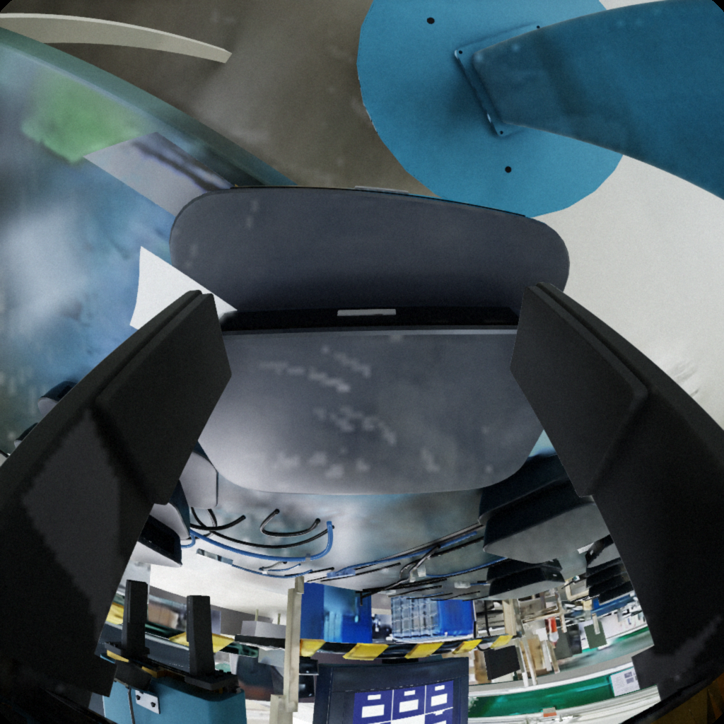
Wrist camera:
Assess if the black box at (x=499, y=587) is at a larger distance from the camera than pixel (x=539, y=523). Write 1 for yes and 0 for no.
1

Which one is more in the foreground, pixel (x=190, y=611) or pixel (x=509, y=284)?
pixel (x=509, y=284)

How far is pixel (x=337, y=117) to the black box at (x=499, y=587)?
~104.1 centimetres

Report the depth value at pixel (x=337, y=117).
~69.7 centimetres

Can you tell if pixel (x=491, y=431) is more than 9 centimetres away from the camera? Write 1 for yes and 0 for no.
1

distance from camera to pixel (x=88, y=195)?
~12.1 centimetres

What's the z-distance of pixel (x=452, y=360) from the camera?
~11.6 centimetres

